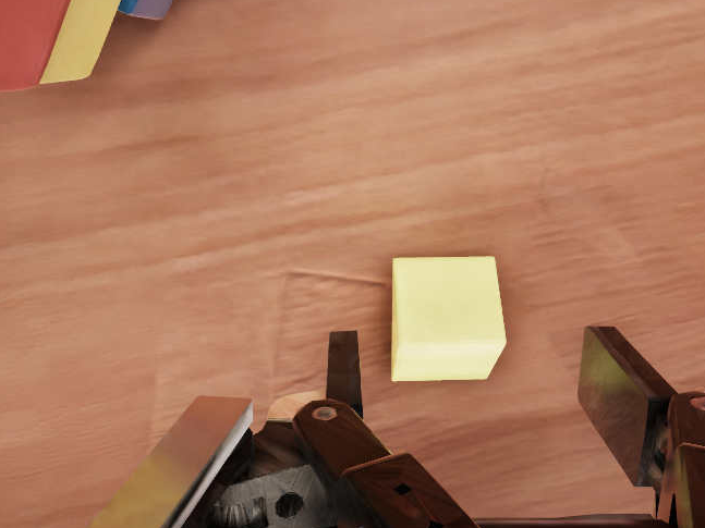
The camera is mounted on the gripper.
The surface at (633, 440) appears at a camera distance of 136 millimeters.
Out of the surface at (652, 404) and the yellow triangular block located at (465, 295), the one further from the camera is the yellow triangular block located at (465, 295).
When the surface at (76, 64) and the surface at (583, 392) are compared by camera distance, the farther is the surface at (583, 392).
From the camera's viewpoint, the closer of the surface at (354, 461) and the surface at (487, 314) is the surface at (354, 461).
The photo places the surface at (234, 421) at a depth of 112 millimeters.
